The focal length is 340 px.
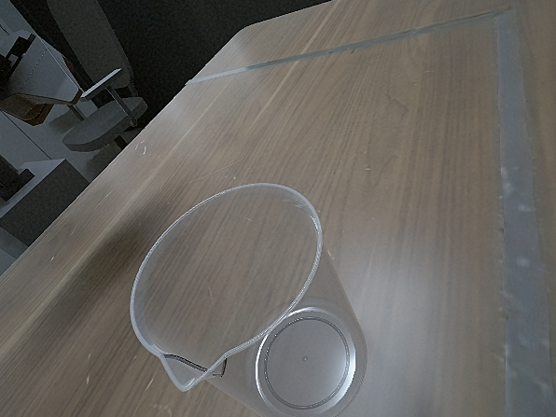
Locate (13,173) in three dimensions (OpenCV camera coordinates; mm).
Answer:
(-413, -56, 538)

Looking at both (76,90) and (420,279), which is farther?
(76,90)

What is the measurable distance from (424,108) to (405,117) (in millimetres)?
18

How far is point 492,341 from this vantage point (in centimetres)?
15.9

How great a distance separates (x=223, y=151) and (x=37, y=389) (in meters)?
0.26

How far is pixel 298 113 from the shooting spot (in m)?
0.38

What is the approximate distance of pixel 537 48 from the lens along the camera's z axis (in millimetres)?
294

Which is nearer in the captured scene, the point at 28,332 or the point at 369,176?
the point at 369,176

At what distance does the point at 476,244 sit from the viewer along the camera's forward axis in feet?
0.64

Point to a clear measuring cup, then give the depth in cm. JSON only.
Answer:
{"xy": [232, 316], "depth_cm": 18.4}

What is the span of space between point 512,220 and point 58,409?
303mm

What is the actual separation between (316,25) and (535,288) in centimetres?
51.3

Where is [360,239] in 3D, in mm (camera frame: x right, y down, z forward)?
(54, 20, 227)

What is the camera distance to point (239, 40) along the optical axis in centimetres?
66.1

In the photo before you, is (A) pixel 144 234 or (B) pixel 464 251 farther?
(A) pixel 144 234

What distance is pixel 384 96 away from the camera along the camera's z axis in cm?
33.3

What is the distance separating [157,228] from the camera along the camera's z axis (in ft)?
1.07

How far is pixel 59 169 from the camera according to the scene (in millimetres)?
564
